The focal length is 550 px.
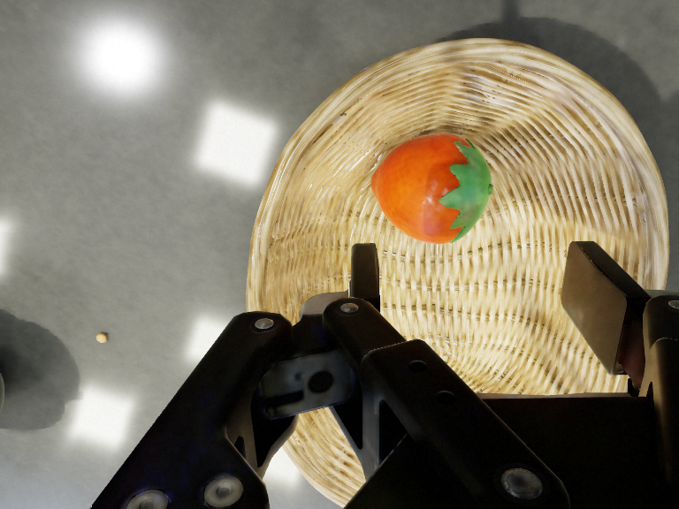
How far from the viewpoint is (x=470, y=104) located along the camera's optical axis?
212mm

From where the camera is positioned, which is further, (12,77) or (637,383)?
(12,77)

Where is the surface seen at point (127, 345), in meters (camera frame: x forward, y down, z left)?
(0.296, 0.050, 0.115)

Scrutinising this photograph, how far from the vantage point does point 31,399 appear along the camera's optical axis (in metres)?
0.314

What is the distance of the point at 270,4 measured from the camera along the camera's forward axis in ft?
0.733

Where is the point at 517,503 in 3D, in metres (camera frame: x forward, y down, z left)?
(0.066, 0.030, -0.022)

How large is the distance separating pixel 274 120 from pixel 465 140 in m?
0.084

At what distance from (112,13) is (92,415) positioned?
0.219m

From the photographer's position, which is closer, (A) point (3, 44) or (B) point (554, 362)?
(A) point (3, 44)

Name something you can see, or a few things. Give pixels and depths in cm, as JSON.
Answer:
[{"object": "red strawberry", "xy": [443, 167], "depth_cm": 20.4}]

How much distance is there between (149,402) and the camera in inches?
12.26

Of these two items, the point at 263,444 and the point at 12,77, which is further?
the point at 12,77

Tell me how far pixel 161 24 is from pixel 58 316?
161 millimetres

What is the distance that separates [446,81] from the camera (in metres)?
0.196

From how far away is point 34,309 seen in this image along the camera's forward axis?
0.288m

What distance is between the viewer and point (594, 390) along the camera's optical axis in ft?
0.808

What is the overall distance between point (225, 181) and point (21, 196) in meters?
0.100

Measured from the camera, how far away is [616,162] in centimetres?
19.6
